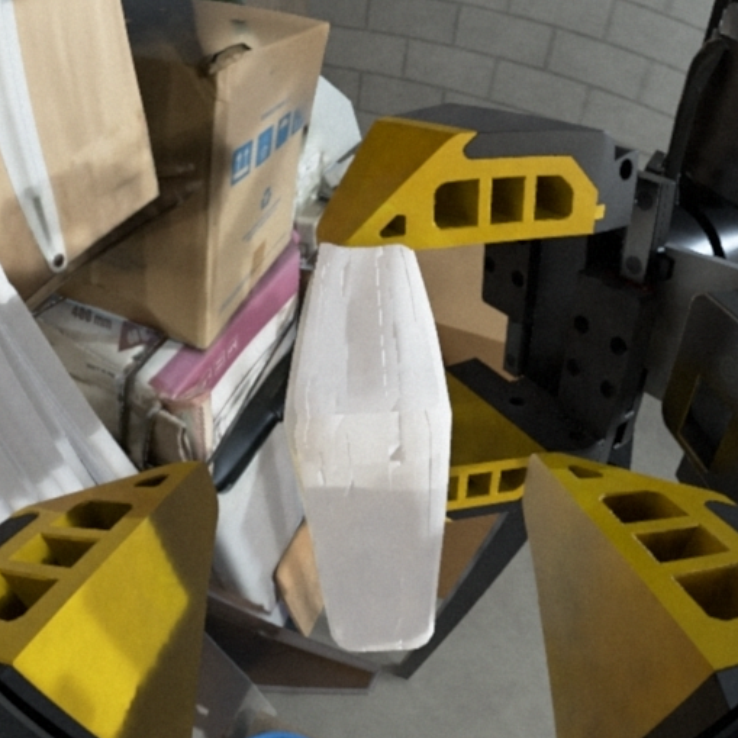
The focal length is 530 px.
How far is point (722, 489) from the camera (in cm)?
10.3
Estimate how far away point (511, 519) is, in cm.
62.6
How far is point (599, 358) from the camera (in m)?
0.153
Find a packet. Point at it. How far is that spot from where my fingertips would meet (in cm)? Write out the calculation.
Where the fingertips would meet: pixel (364, 479), depth ≈ 10.0 cm
Packet: pixel (357, 360), depth ≈ 7.5 cm
Ahead = object depth - fingertip depth = 7.5 - 10.0 = -2.5 cm
Right of the fingertips ≈ 0.0 cm
Down from the fingertips ≈ -2.1 cm
Total distance = sqrt(ahead^2 + right^2 + down^2) = sqrt((-2.5)^2 + 0.0^2 + (-2.1)^2) = 3.3 cm
